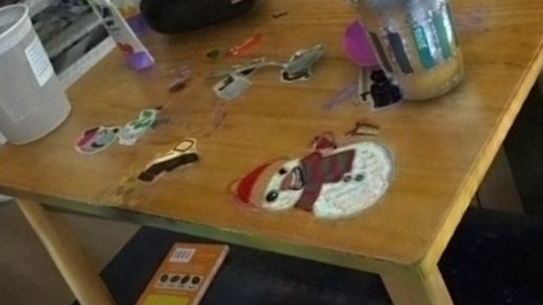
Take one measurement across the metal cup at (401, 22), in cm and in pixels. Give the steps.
Actual size ~ 7.8 cm
Edge pixels: (363, 30), (453, 13)
Size in the image = sqrt((453 - 363)**2 + (30 - 13)**2) = 92 px
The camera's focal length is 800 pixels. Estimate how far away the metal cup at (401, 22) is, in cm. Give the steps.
Distance = focal length * actual size / size in the image = 800 * 7.8 / 92 = 67.8 cm
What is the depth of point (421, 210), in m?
0.596
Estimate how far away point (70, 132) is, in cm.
94.0
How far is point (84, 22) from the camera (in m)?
3.016
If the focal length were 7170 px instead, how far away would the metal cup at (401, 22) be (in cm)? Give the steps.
Distance = focal length * actual size / size in the image = 7170 * 7.8 / 92 = 607.9 cm
